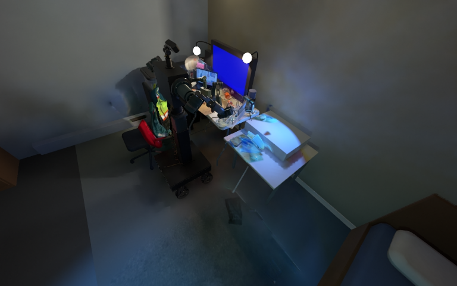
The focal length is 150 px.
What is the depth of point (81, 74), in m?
1.961
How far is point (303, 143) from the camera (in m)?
1.658
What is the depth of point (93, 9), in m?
1.704
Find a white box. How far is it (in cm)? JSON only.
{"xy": [293, 138], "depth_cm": 166.9}
